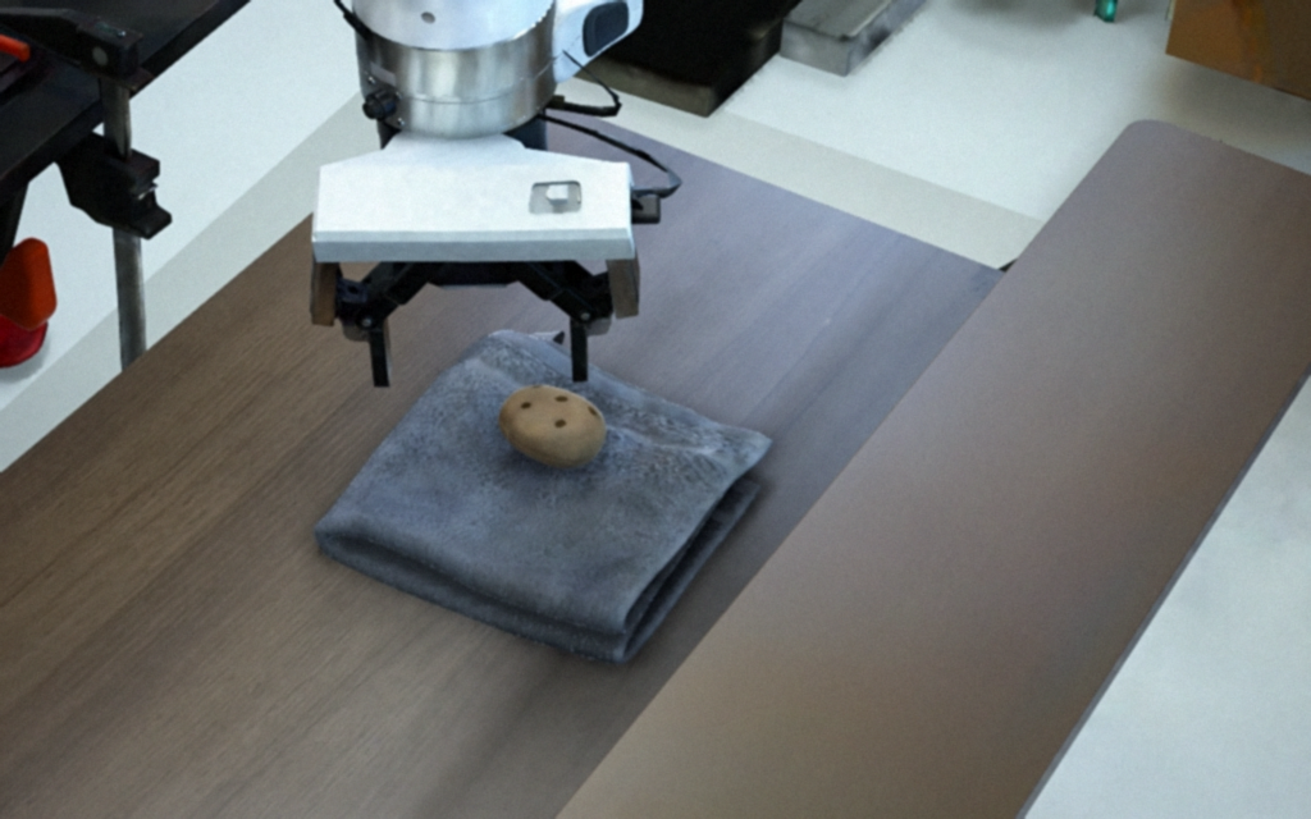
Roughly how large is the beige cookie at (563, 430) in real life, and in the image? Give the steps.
Real span ≈ 5.1 cm
Edges: (505, 401), (600, 449)
Span in the image = √((600 - 505)² + (449 - 401)²) = 106 px
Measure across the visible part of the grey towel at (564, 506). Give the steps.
Real span ≈ 16.7 cm
Edges: (398, 421), (695, 574)
Span in the image = √((695 - 398)² + (574 - 421)²) = 334 px
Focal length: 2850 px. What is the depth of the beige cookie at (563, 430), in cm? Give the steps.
Distance = focal length × real span / span in the image = 2850 × 5.1 / 106 = 137.1 cm
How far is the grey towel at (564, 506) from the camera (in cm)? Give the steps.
Distance = focal length × real span / span in the image = 2850 × 16.7 / 334 = 142.5 cm
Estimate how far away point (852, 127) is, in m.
2.92
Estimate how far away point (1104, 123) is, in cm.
295.9
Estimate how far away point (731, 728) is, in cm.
111.3
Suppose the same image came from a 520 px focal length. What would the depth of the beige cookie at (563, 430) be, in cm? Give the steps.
Distance = focal length × real span / span in the image = 520 × 5.1 / 106 = 25.0 cm
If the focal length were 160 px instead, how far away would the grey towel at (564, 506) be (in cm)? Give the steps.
Distance = focal length × real span / span in the image = 160 × 16.7 / 334 = 8.0 cm
